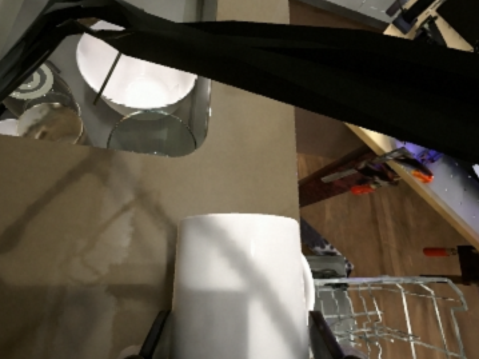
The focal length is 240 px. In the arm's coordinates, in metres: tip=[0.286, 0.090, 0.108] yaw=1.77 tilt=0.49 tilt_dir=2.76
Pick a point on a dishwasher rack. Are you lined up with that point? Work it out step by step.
Dishwasher rack: at (324, 275)
Spot straight below the gripper: (230, 304)
Error right in the image ~ 0.222 m
Error up in the image ~ 0.005 m
Image right, in the arm's axes = (cos(yaw), sin(yaw)) = (cos(1.77), sin(1.77)) = (-0.198, 0.980)
Image up, in the arm's axes = (-sin(yaw), cos(yaw)) = (-0.980, -0.198)
Move = error right * image right + error up * image up = 0.222 * (-0.198, 0.980) + 0.005 * (-0.980, -0.198) = (-0.049, 0.217) m
Goal = tip + move = (0.286, 0.090) + (-0.049, 0.217) = (0.237, 0.307) m
Distance to move = sqrt((-0.049)**2 + 0.217**2) = 0.222 m
Lined up (within 0.02 m)? 0.222 >= 0.02, so no
